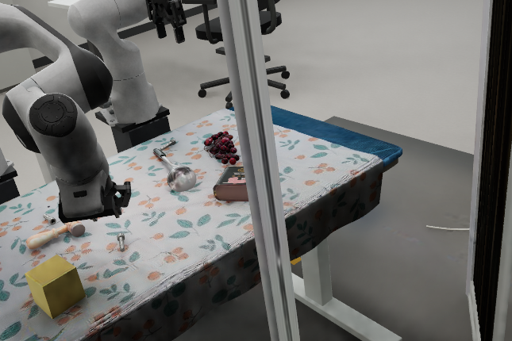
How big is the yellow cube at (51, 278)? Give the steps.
Actual size ≈ 9.5 cm
Opposite edges: (42, 263), (69, 307)
Size in pixels = √((69 − 42)² + (307 − 263)²) = 52 px
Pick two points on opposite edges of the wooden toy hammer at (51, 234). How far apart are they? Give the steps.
Actual size ≈ 12.3 cm
Opposite edges: (26, 242), (83, 226)
Size in pixels = √((83 − 26)² + (242 − 226)²) = 59 px
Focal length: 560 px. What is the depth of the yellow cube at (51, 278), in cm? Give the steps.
Distance = focal length × actual size ÷ size in pixels = 560 × 9.5 ÷ 52 = 102.3 cm
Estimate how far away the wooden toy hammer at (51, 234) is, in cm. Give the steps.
Distance = focal length × actual size ÷ size in pixels = 560 × 12.3 ÷ 59 = 116.7 cm
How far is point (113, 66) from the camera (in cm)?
164.0
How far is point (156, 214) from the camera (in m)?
1.24
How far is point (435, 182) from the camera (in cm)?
239.5
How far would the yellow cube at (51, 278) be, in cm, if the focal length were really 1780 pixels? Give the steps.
Distance = focal length × actual size ÷ size in pixels = 1780 × 9.5 ÷ 52 = 325.2 cm
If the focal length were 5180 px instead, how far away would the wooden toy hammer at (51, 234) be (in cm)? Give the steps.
Distance = focal length × actual size ÷ size in pixels = 5180 × 12.3 ÷ 59 = 1079.9 cm
